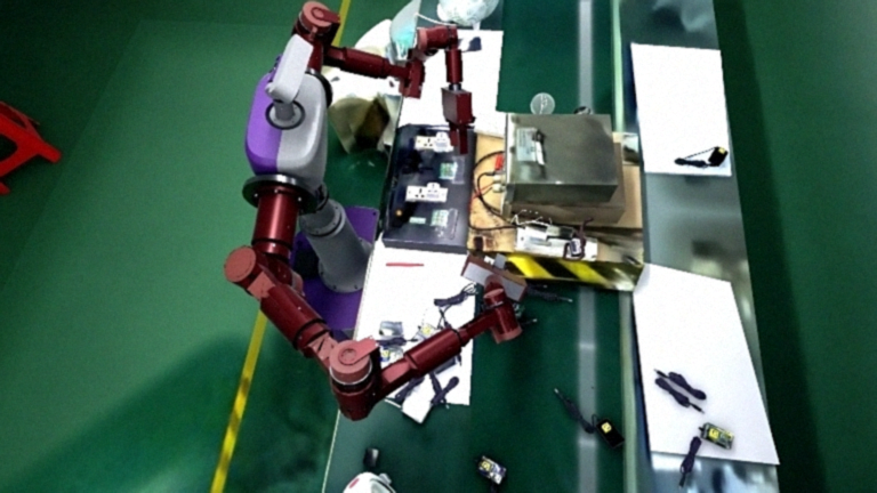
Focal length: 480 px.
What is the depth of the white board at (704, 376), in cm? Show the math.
Physical span: about 49.1 cm
Edge pixels: (693, 274), (714, 457)
Span in pixels = sqrt((714 - 693)^2 + (457 - 274)^2) = 184 px
Distance = focal length * physical span / span in pixels = 480 * 49.1 / 184 = 128.1 cm
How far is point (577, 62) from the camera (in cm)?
177.4
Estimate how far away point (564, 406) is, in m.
1.285
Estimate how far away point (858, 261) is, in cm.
222.3
